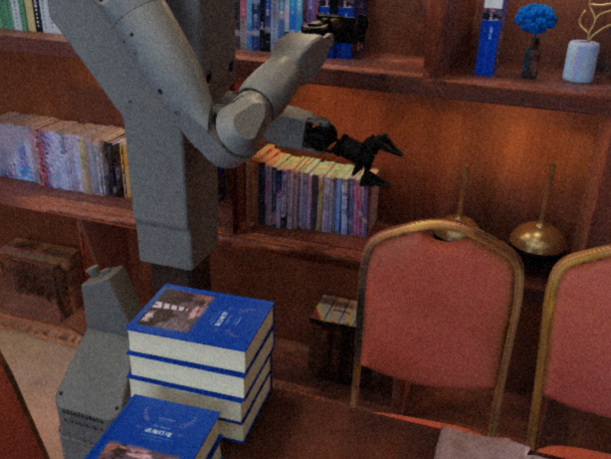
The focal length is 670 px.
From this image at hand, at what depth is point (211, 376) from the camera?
1.099m

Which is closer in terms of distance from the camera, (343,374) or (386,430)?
(386,430)

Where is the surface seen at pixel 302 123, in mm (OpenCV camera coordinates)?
(-9, -276, 1742)

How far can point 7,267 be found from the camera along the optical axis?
2718 millimetres

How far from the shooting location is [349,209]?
2184 mm

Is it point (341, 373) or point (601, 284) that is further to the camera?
point (341, 373)

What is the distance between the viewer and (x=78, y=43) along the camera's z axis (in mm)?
1524

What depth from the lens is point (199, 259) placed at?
1736 mm

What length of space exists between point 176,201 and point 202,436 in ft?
2.392

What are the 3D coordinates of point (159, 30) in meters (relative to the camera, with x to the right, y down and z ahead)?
(-0.273, -0.373, 1.249)

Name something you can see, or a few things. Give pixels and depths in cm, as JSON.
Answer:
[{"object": "blue book", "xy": [178, 318], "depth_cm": 113.4}]

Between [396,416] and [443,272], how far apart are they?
1.284ft

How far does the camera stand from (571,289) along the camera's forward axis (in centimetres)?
158.8

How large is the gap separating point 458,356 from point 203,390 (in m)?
0.789

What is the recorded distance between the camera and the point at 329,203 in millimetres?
2191

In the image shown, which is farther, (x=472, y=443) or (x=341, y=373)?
(x=341, y=373)

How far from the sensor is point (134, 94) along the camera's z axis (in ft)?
5.025

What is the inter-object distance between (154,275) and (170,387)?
0.688m
